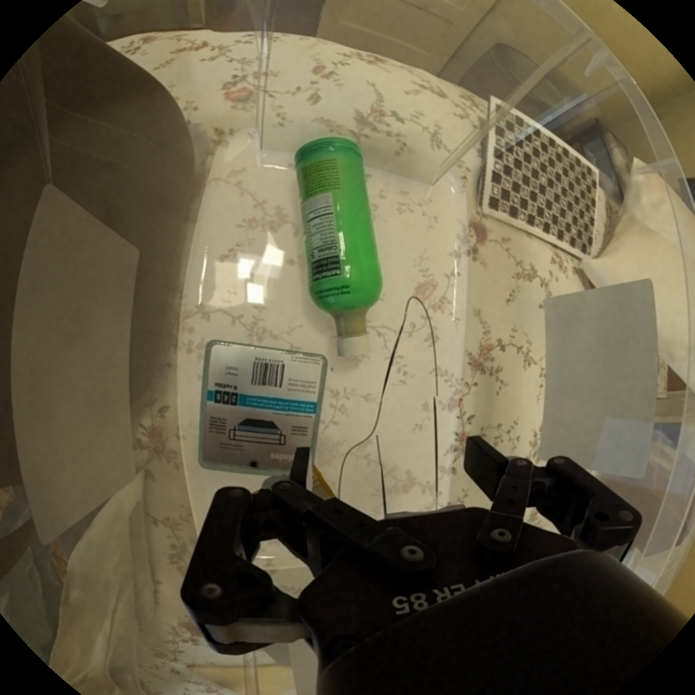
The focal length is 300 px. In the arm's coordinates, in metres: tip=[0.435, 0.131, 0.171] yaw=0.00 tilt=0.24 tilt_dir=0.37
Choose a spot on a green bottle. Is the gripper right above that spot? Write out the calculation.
Green bottle: at (339, 172)
Spot straight below the gripper: (332, 405)
Offset right in the image ≈ -0.007 m (as if seen from straight overhead; perspective puts the point's pixel right of the landing spot)
Offset up in the image ≈ 0.207 m
Image right, in the arm's axes = (cos(yaw), sin(yaw)) = (cos(0.00), sin(0.00)) = (1.000, 0.000)
Image up, in the arm's axes = (-sin(yaw), cos(yaw)) = (0.000, 1.000)
Move = offset right × image right + offset up × image up = -0.007 × (1.000, 0.000) + 0.207 × (0.000, 1.000) = (-0.007, 0.207) m
New position = tip + move = (0.435, 0.131) + (-0.007, 0.207) = (0.428, 0.338) m
Length of the move = √((-0.007)² + 0.207²) = 0.207 m
Lined up (within 0.02 m)? 0.207 ≥ 0.02, so no
